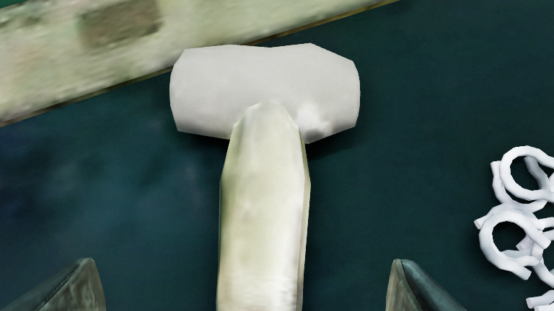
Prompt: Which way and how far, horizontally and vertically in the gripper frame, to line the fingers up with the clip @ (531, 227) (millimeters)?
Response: 87 millimetres right and 30 millimetres down

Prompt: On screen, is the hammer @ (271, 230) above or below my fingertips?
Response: above

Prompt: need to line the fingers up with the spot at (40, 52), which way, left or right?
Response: left

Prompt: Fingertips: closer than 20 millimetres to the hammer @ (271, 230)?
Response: no

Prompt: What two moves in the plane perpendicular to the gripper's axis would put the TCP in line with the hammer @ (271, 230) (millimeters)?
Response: 5 millimetres right and 20 millimetres down

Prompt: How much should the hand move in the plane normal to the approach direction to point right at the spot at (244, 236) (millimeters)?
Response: 2 millimetres left and 22 millimetres down

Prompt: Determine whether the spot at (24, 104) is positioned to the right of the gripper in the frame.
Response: no

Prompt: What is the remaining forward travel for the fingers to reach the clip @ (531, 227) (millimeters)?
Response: about 53 millimetres

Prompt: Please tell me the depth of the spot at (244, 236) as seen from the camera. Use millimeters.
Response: about 135 millimetres

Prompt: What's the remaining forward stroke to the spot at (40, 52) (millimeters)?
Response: about 110 millimetres

